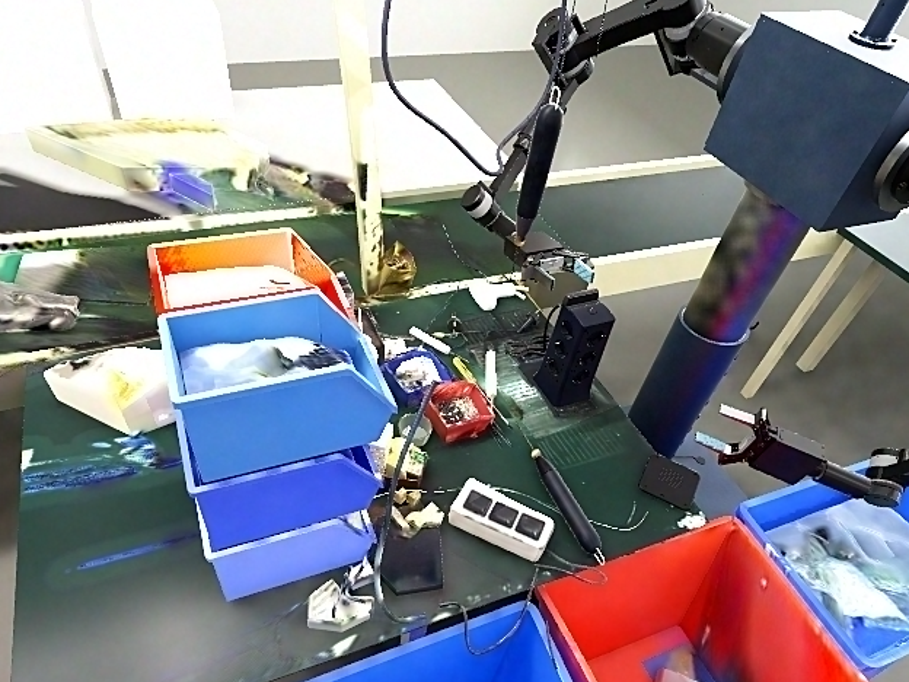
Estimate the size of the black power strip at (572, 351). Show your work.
Physical size ≈ 25.1 cm
Opposite edges: (555, 406), (593, 288)
Size in the image = sqrt((593 - 555)^2 + (406 - 288)^2) = 124 px
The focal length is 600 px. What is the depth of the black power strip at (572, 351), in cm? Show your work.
Depth = focal length * physical size / size in the image = 600 * 25.1 / 124 = 121.5 cm
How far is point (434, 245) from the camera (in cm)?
167.1
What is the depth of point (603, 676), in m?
1.306
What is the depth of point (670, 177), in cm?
206.5
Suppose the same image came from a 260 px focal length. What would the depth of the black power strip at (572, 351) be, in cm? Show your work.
Depth = focal length * physical size / size in the image = 260 * 25.1 / 124 = 52.6 cm
